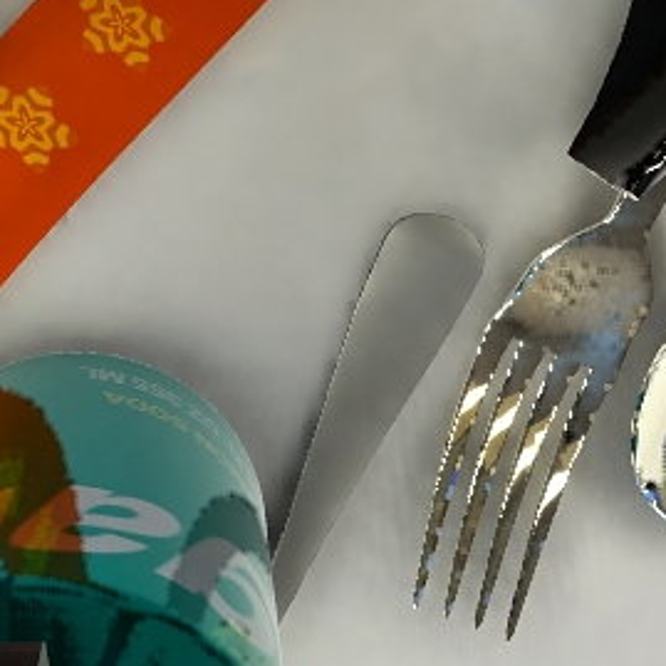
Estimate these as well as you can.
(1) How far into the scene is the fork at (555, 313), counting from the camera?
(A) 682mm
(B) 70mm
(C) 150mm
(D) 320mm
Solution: D
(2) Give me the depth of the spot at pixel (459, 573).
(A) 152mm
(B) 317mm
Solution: B
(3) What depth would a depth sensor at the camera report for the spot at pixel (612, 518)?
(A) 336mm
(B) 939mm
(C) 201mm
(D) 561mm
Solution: A
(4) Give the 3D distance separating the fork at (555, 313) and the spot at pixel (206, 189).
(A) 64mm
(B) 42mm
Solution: A
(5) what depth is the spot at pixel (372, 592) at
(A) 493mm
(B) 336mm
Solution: B
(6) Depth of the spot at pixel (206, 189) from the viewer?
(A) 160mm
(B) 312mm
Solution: B
